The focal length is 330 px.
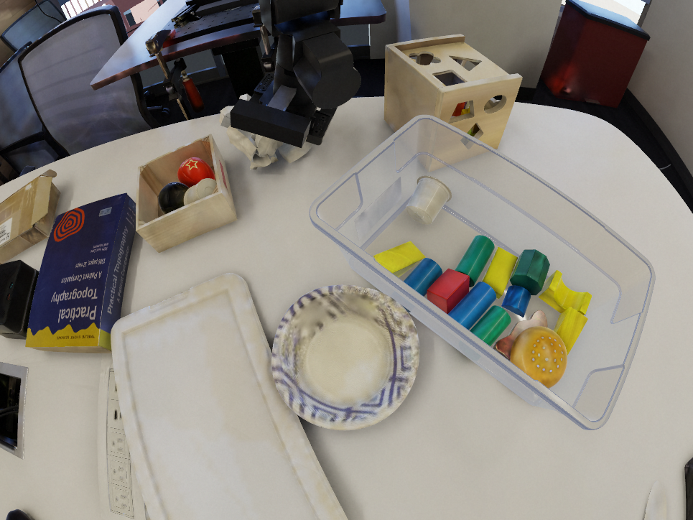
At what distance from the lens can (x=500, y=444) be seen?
0.950 feet

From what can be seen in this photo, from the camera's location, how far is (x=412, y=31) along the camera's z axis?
1327mm

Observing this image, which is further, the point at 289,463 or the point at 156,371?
the point at 156,371

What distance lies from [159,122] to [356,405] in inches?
87.18

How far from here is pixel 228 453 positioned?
28.0 centimetres

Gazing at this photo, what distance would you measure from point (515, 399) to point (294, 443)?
24.1 centimetres

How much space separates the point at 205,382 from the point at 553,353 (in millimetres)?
376

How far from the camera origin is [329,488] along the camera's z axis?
262 mm

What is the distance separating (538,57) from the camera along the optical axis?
1.398m

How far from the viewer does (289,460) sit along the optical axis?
0.909ft

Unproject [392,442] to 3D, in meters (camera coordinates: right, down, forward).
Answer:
(0.047, 0.188, 0.304)

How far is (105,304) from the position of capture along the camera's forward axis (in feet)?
1.164

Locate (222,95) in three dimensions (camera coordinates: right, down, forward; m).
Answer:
(-0.814, -1.072, 1.867)

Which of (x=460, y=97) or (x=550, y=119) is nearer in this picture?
(x=460, y=97)

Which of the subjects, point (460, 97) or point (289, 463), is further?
point (460, 97)

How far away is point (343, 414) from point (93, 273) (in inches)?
15.08

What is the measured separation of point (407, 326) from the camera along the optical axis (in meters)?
0.316
